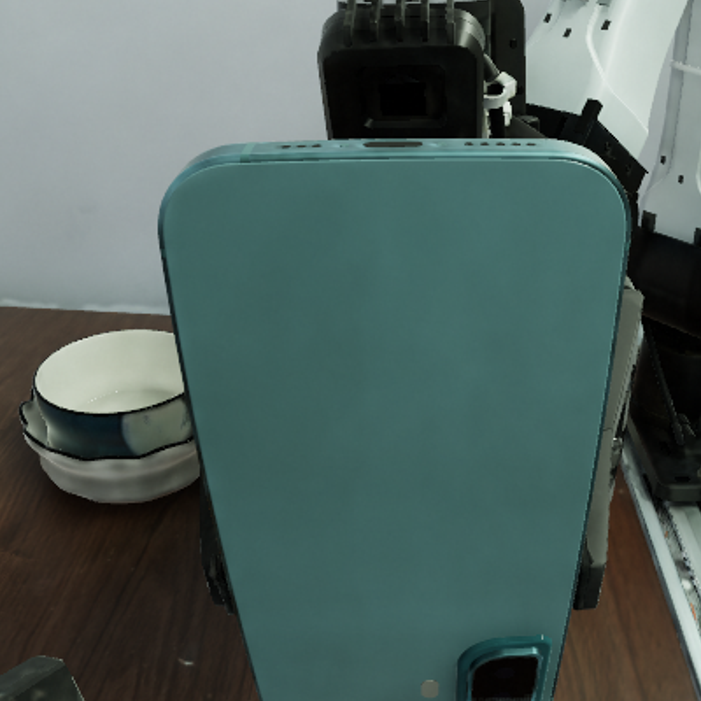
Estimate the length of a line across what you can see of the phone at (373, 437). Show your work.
Real span ≈ 7.0 cm
Opposite edges: (194, 437), (602, 437)
Span in pixels = 602 - 194 = 408 px
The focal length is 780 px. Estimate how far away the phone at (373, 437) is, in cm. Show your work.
Distance = focal length × real span / span in pixels = 780 × 7.0 / 408 = 13.4 cm
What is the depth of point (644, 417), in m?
0.539
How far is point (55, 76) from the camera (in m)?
0.661
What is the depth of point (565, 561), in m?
0.148
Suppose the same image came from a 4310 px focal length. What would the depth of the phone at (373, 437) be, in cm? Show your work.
Distance = focal length × real span / span in pixels = 4310 × 7.0 / 408 = 73.9 cm
